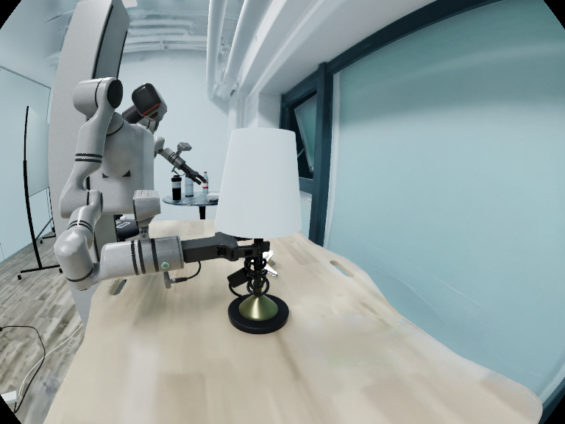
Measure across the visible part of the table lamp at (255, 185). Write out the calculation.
Actual span ≈ 13.0 cm
Opposite edges: (220, 185), (299, 185)
Apparent span = 299 − 220 = 79 px
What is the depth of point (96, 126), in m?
0.360
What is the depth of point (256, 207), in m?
0.342
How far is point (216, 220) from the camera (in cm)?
38.2
